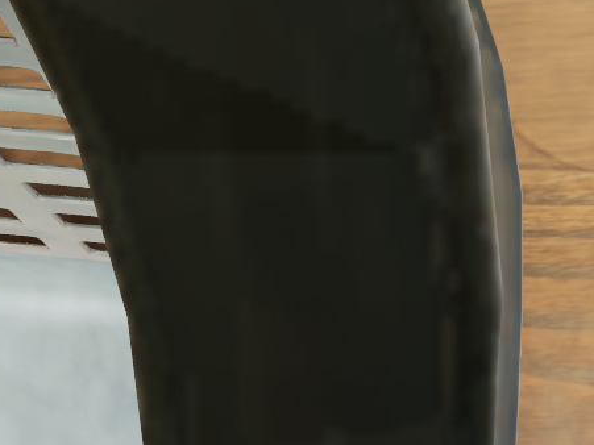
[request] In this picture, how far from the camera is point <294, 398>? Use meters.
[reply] Looks like 0.067 m.
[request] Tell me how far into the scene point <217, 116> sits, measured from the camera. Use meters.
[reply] 0.063 m or so.
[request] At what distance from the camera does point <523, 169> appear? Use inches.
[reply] The camera is 15.9 in from point <523, 169>.
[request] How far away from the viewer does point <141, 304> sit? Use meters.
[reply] I'd say 0.067 m.
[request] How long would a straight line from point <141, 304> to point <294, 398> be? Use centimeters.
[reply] Somewhere around 0.8 cm.
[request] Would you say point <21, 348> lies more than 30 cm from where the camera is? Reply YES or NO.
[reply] YES.
